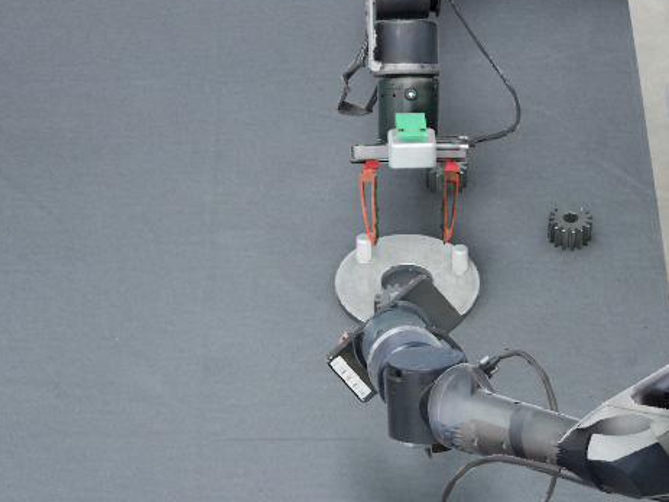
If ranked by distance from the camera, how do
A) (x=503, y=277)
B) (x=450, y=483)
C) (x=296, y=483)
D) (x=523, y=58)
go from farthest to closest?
(x=523, y=58) > (x=503, y=277) > (x=296, y=483) > (x=450, y=483)

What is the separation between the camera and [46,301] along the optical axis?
2.446m

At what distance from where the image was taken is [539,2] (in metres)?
2.797

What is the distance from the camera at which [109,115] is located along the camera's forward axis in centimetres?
266.0

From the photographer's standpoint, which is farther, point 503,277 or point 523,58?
point 523,58

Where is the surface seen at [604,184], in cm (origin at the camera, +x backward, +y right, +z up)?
(-256.4, 26.9, 6.6)

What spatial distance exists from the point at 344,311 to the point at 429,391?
49.5 cm

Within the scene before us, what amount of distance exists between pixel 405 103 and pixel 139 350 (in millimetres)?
338

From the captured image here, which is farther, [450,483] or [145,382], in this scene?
[145,382]

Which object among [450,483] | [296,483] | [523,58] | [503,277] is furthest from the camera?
[523,58]

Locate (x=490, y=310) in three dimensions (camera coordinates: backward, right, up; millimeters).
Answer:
(-2428, 147, -56)

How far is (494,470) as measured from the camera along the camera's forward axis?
227.2 cm

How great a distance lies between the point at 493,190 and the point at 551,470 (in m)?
0.755

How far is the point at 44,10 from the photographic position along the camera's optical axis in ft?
9.188

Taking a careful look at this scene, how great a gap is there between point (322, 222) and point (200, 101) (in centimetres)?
23.3

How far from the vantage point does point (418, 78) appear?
92.69 inches

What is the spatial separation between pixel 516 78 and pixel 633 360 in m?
0.435

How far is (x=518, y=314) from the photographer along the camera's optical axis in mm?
2423

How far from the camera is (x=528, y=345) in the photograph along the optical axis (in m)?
2.392

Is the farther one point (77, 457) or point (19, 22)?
point (19, 22)

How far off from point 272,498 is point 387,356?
12.61 inches

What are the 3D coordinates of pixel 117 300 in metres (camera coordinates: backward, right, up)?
(-2.446, -0.206, -0.047)

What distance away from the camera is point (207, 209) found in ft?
8.350
